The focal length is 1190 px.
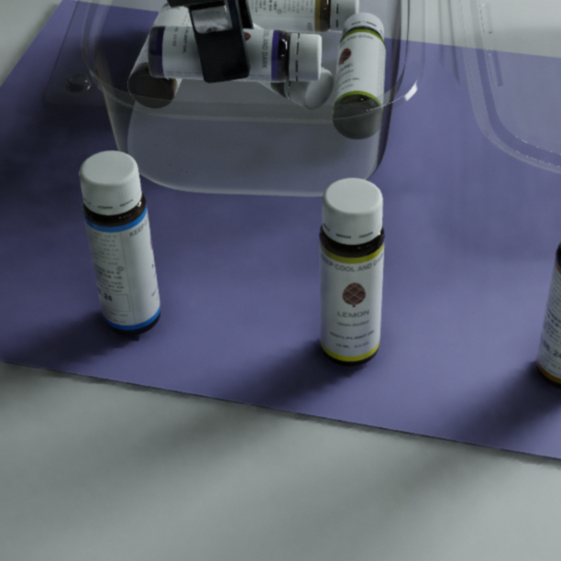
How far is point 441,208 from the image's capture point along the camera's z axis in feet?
1.742

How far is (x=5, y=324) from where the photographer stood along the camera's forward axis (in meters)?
0.486

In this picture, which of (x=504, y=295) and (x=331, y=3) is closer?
(x=504, y=295)

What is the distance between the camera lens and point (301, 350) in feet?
1.549

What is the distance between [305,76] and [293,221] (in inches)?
2.69

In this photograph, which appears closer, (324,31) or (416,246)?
(416,246)

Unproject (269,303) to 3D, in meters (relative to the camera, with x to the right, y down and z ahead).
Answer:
(-0.005, 0.010, 0.491)

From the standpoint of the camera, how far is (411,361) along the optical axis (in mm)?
466

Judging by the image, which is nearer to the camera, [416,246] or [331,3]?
[416,246]

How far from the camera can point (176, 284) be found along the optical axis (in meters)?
0.501

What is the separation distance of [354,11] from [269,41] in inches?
3.56

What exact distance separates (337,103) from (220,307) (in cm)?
12.3

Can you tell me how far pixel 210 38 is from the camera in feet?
1.727

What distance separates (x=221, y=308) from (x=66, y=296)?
66mm

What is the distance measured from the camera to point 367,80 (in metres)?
0.557

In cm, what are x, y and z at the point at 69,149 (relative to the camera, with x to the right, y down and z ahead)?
(-10.1, -6.2, 56.8)

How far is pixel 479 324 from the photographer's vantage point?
479mm
